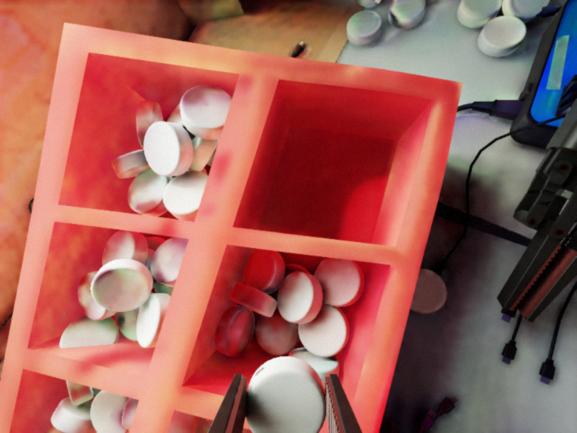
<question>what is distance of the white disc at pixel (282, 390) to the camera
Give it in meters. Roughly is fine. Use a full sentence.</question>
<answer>Relative to the camera, the white disc at pixel (282, 390) sits at a depth of 0.17 meters.</answer>
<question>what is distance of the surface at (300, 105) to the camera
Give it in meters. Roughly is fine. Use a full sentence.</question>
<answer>Relative to the camera, the surface at (300, 105) sits at a depth of 0.28 meters.</answer>
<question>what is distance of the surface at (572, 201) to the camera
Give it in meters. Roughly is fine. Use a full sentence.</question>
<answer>Relative to the camera, the surface at (572, 201) sits at a depth of 0.22 meters.</answer>
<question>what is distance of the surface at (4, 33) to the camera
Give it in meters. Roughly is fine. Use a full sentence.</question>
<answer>Relative to the camera, the surface at (4, 33) sits at a depth of 0.31 meters.</answer>
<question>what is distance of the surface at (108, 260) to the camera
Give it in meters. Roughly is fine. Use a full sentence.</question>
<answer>Relative to the camera, the surface at (108, 260) sits at a depth of 0.29 meters.</answer>
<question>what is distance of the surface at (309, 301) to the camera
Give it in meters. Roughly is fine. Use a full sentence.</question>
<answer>Relative to the camera, the surface at (309, 301) sits at a depth of 0.26 meters.</answer>
